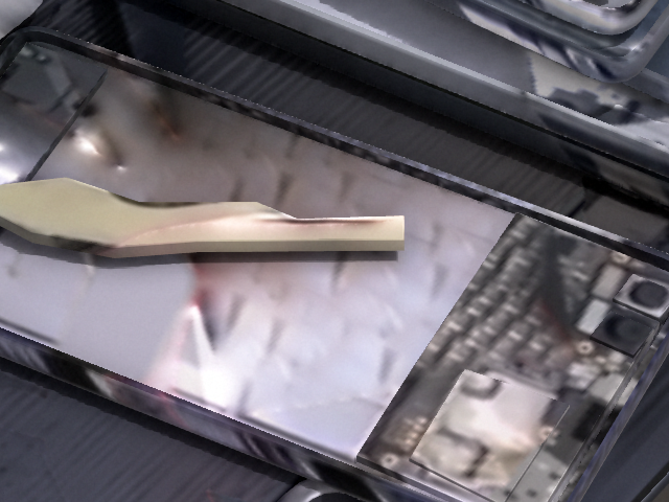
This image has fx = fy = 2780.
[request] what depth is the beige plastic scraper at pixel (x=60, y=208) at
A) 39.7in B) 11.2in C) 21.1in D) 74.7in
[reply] C
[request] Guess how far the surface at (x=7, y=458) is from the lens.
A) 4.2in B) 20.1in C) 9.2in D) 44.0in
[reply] B
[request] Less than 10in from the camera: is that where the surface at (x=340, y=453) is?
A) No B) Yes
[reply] A
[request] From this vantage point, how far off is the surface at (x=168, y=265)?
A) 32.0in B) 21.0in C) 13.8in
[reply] B
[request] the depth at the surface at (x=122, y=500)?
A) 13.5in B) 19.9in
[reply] B
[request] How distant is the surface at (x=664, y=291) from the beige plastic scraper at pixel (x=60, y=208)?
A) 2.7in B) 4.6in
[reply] B
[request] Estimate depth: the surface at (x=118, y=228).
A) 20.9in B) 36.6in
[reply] A
